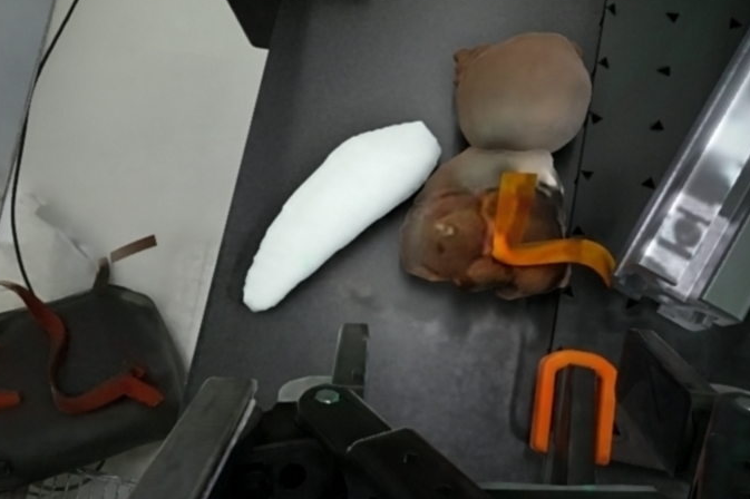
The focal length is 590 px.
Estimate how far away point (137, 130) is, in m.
1.11
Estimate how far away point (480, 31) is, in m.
0.27
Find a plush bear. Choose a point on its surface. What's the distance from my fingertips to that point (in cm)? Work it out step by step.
Where the fingertips would meet: at (489, 345), depth: about 17.2 cm
Plush bear: at (479, 206), depth: about 22.8 cm
Ahead = object depth - fingertip depth = 22.8 - 17.2 = 5.6 cm
Right of the fingertips: about 0.7 cm
Down from the fingertips: about -4.9 cm
Distance = sqrt(ahead^2 + right^2 + down^2) = sqrt(5.6^2 + 0.7^2 + (-4.9)^2) = 7.5 cm
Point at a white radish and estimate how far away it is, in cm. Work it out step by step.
Pixel: (359, 165)
Edge pixels: (247, 273), (427, 128)
Apparent size = sqrt((427 - 247)^2 + (273 - 128)^2) = 231 px
Real size: about 9.9 cm
Depth = focal length * real size / apparent size = 590 * 9.9 / 231 = 25.3 cm
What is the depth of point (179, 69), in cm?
112.1
